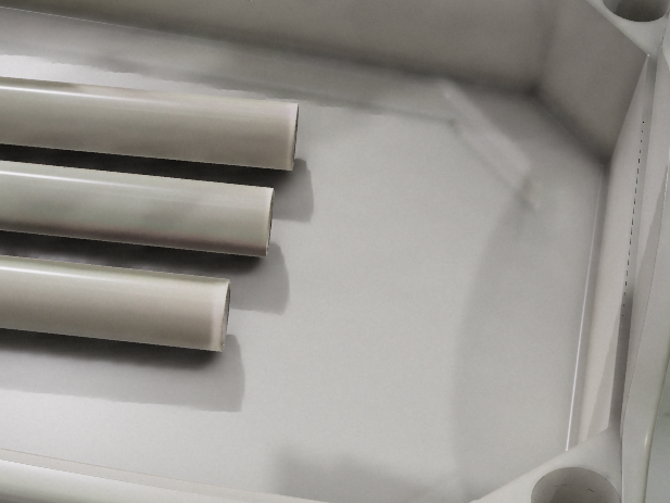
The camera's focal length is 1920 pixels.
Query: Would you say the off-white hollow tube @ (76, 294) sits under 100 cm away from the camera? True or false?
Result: True.
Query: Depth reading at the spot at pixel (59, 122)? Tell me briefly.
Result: Somewhere near 74.3 cm.
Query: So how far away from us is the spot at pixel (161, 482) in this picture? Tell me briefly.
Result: It's 60.9 cm away.
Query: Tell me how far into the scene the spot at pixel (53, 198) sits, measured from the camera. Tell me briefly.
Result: Estimated at 71.4 cm.
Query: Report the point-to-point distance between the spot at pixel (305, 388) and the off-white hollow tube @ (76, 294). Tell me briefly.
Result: Just about 8.9 cm.
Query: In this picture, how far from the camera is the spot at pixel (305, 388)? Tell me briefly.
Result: About 69.5 cm.
